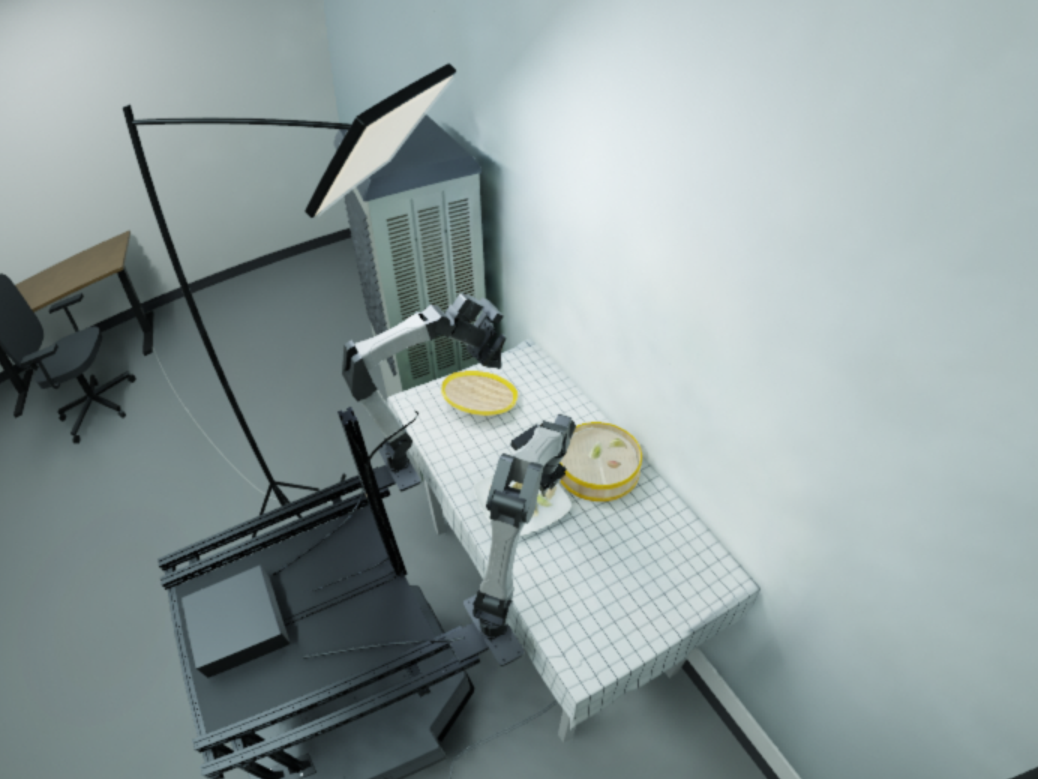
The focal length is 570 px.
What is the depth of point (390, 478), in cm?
167.7
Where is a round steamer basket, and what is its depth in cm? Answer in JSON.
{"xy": [599, 496], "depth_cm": 161.9}
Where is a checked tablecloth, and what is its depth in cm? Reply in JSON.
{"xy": [632, 569], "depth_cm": 148.0}
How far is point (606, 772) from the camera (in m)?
1.75
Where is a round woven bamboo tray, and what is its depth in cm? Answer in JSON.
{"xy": [486, 398], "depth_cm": 191.7}
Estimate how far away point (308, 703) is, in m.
1.21
